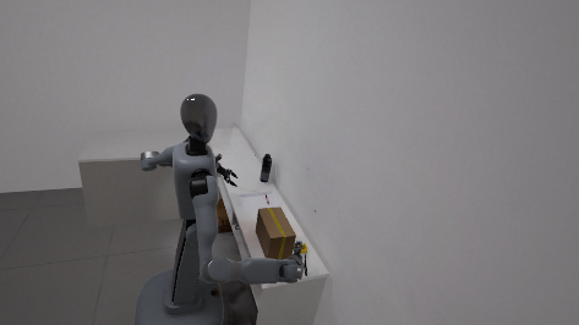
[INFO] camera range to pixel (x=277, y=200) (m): 2.20
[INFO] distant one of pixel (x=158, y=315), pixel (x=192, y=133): pixel (x=158, y=315)
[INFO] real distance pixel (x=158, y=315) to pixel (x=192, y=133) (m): 1.21
